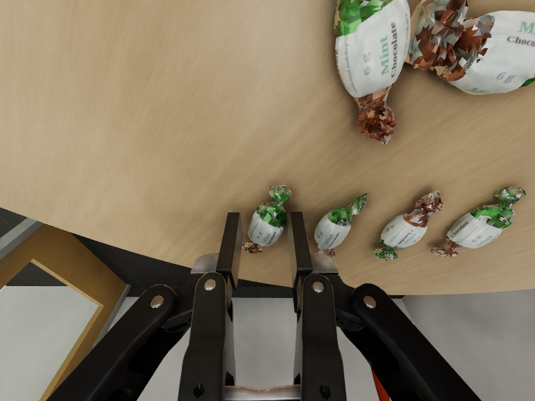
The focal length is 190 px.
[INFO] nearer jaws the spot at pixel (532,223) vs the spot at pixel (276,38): The spot at pixel (276,38).
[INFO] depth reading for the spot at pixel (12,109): 0.080 meters.
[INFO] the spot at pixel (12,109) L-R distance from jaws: 0.107 meters to the left.
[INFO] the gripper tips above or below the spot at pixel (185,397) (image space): Above.
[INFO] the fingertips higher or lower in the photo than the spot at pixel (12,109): Lower.
